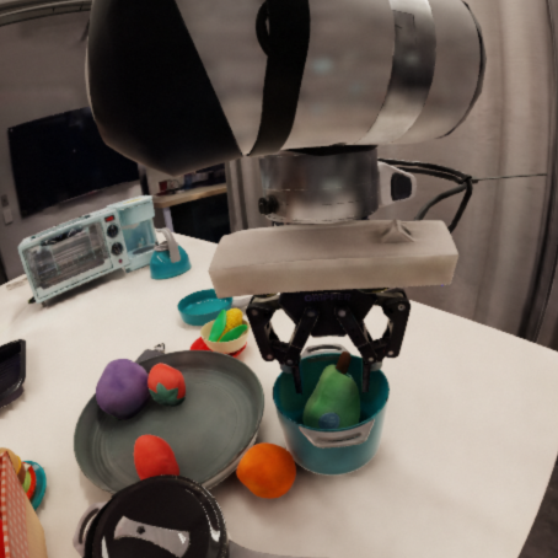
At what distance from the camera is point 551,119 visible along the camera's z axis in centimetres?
64.1

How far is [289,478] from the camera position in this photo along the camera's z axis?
0.27 metres

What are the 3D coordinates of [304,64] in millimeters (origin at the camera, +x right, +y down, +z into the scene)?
(6, -72, 97)

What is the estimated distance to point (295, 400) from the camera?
0.36 m

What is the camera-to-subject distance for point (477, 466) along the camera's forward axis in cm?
26.2

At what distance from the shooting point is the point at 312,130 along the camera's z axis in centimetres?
12.5

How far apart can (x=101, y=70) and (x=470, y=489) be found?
1.294 ft

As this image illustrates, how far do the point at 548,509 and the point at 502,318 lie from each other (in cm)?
72.8

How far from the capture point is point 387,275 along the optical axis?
16.6 cm

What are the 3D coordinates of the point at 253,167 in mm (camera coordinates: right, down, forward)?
(-143, -594, 1731)

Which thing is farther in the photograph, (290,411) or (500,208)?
(500,208)

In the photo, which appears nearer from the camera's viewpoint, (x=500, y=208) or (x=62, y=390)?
(x=62, y=390)

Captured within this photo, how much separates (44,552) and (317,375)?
0.37 metres

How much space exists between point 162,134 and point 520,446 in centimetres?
41.6

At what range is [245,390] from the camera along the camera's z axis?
0.42 meters

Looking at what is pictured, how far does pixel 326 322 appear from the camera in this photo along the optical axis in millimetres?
281

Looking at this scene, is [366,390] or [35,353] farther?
[35,353]
